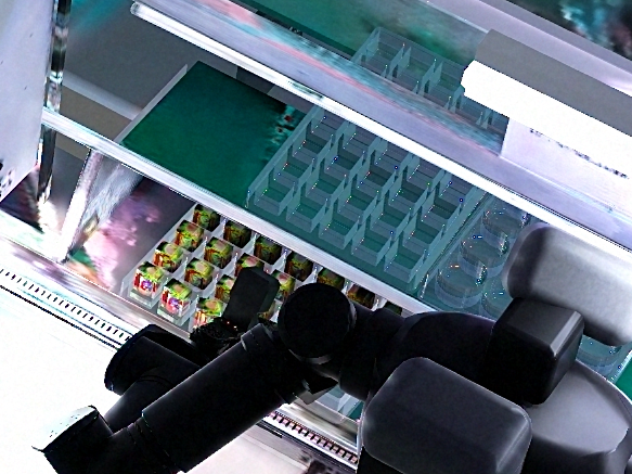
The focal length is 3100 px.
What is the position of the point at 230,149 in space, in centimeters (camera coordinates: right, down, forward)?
(-11.3, -11.6, 409.5)

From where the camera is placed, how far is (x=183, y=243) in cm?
416.2

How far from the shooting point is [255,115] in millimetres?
4146

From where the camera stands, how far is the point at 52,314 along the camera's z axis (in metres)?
4.347

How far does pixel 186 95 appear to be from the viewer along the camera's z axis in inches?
163.52

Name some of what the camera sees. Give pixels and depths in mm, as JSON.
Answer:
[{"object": "transformer", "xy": [221, 252], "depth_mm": 4136}, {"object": "conveyor rails", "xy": [61, 281], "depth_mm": 4132}]

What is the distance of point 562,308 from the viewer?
10.798ft

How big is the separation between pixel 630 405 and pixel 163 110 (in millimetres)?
1021

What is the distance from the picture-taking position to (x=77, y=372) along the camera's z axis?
13.536ft

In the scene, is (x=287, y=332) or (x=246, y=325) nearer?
(x=287, y=332)

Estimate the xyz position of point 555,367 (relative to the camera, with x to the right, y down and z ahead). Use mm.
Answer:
(252, 137, 3264)

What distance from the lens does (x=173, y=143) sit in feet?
13.409

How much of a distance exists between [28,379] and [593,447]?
1071mm

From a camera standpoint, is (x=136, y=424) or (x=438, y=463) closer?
(x=438, y=463)

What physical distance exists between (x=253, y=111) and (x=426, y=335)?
87.1cm

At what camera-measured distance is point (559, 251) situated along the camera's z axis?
3.285m

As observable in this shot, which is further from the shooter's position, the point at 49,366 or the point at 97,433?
the point at 49,366

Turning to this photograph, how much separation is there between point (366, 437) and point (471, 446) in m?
0.110
